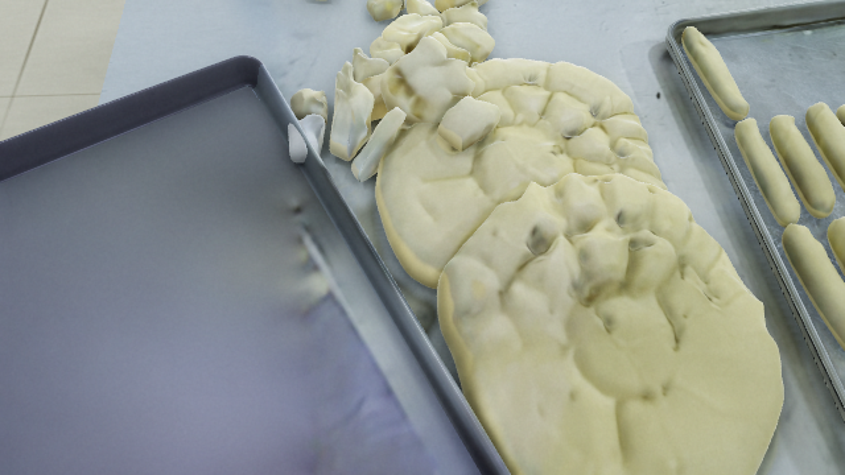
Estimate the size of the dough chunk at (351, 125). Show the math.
True size: about 9.4 cm
Endpoints: (348, 160), (355, 82)
Apparent size = sqrt((355 - 348)^2 + (160 - 82)^2) = 78 px
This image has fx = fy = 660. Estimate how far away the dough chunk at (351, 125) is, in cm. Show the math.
Depth = focal length * true size / apparent size = 660 * 9.4 / 78 = 79.5 cm
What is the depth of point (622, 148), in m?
0.770
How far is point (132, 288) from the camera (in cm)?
71.8
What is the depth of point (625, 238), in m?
0.670
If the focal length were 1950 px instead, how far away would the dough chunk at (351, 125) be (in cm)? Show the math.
Depth = focal length * true size / apparent size = 1950 * 9.4 / 78 = 235.0 cm
